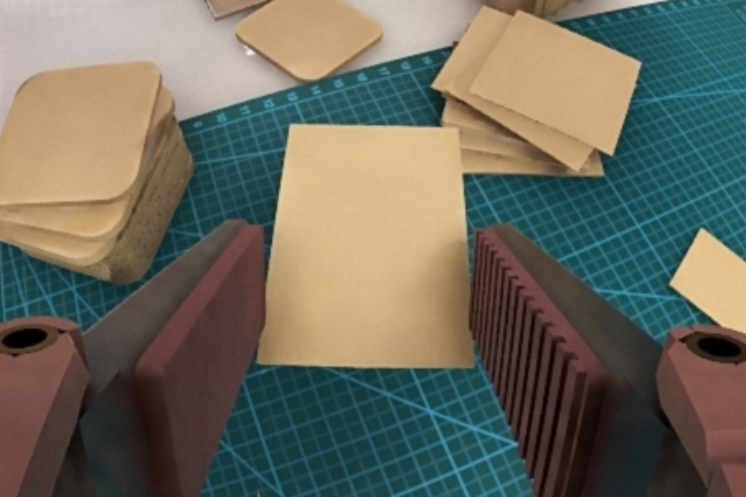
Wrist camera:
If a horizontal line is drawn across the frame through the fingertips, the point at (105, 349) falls below it.
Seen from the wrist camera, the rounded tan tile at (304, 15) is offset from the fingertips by 0.03 meters left.
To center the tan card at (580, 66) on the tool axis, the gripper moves 0.09 meters right and 0.04 meters up.
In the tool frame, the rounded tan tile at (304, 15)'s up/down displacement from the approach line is 0.07 meters up.
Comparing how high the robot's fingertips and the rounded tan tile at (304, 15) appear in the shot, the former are lower.
